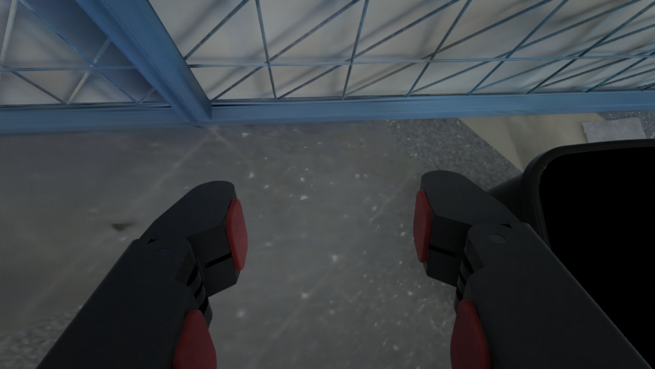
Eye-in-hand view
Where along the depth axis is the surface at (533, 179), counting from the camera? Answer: about 297 millimetres
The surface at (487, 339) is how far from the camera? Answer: about 89 millimetres
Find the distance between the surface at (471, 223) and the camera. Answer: about 135 millimetres
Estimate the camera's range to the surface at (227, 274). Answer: about 156 millimetres
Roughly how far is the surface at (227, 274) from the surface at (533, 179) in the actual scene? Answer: about 289 millimetres
